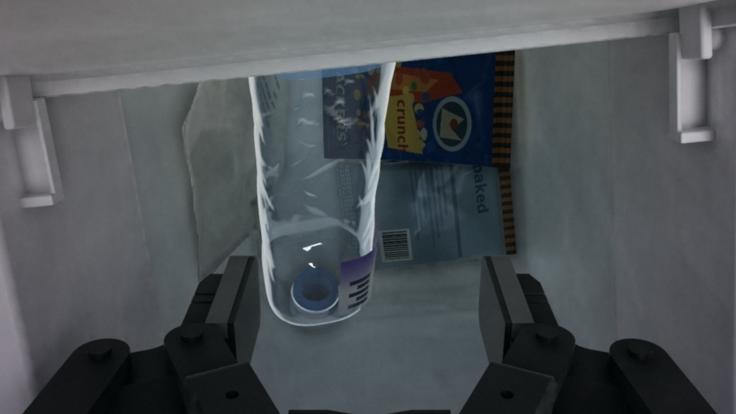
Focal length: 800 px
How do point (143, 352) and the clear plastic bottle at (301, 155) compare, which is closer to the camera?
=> point (143, 352)
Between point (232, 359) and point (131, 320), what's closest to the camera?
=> point (232, 359)
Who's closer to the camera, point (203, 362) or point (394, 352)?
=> point (203, 362)
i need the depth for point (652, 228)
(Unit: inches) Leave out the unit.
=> 8.7
